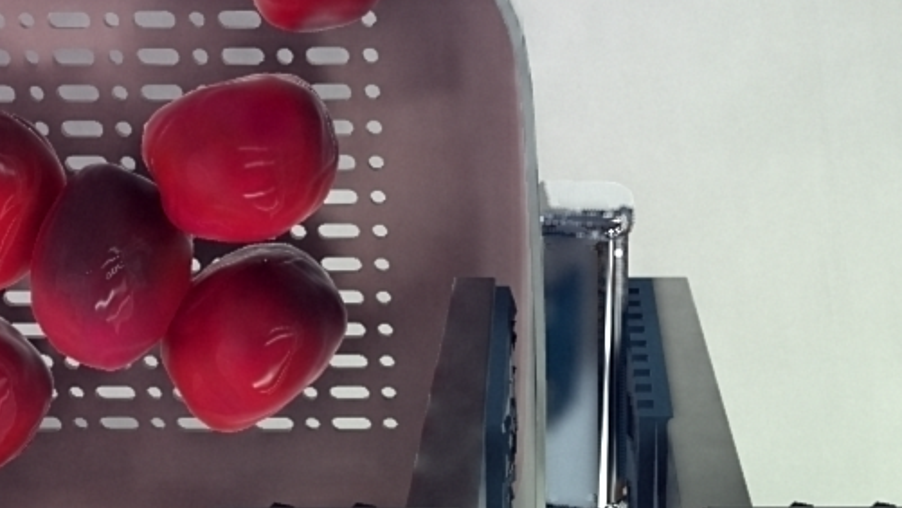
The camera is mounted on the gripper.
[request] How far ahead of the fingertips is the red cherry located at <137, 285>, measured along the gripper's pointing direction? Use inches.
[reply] 0.8
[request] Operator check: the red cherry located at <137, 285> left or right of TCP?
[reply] left
